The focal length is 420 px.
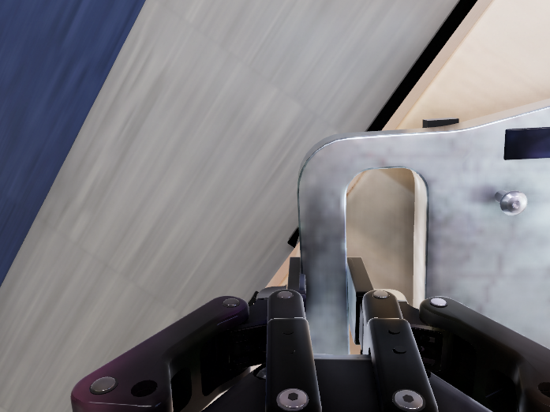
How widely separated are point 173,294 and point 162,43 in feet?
1.968

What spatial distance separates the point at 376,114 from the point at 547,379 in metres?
0.840

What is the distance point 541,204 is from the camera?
154mm

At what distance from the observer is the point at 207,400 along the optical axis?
133 millimetres

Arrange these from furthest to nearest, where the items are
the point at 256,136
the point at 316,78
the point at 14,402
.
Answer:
the point at 14,402, the point at 256,136, the point at 316,78

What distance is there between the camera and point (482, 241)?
0.524 feet

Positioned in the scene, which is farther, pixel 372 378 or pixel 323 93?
pixel 323 93

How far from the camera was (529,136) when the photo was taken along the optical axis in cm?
14.7

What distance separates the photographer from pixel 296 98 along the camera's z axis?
35.89 inches

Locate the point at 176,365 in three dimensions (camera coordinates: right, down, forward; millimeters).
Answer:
(-27, 44, 119)

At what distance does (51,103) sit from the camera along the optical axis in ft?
3.319

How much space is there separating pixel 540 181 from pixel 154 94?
924 mm

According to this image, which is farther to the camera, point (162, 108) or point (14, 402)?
point (14, 402)

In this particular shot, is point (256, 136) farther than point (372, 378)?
Yes

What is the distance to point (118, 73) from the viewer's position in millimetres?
965

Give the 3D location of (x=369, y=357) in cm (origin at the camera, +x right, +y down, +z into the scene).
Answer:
(2.6, 4.2, 11.7)

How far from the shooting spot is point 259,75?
91.2 cm

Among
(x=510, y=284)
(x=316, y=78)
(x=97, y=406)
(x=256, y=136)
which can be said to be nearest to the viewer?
(x=97, y=406)

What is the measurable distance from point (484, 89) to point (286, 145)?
0.772 m

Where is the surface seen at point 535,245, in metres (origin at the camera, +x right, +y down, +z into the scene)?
(0.101, 0.015, 0.158)

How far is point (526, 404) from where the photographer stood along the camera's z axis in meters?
0.097

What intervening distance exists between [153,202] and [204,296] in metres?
0.267

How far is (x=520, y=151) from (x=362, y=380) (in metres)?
0.102
